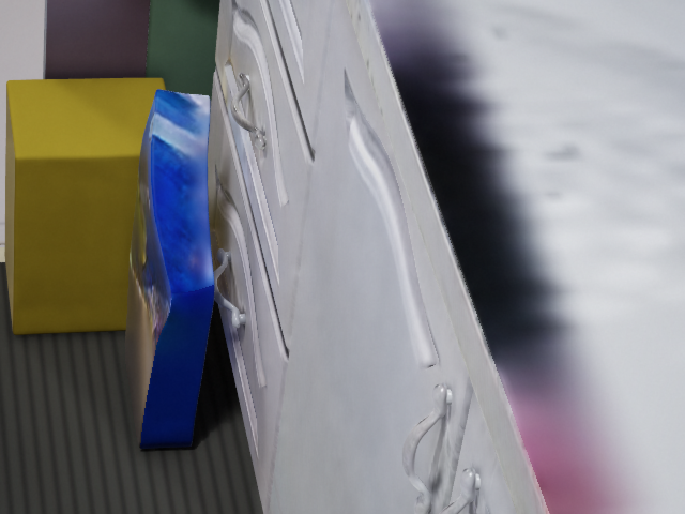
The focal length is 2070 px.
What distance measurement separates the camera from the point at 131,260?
2157 mm

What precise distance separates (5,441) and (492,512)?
100.6 centimetres

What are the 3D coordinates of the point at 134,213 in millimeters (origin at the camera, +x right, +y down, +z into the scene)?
(-214, -45, 2129)

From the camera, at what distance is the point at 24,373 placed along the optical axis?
2.224m

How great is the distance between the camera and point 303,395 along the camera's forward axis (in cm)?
179.5

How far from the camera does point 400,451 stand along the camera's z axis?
1457 mm

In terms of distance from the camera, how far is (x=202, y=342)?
2.054m

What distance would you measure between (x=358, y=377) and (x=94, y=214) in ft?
2.191

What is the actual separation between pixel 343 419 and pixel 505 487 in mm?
441

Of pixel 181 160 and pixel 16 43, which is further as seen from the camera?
pixel 16 43

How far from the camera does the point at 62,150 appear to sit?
83.74 inches

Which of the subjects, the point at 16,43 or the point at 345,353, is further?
the point at 16,43

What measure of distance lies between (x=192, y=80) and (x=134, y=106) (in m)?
0.102

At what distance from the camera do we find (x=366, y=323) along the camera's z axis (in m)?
1.547

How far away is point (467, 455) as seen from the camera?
4.227ft

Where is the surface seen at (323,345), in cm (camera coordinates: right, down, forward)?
(-1.5, 7.3, 170.3)

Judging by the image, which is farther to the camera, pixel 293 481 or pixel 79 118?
pixel 79 118
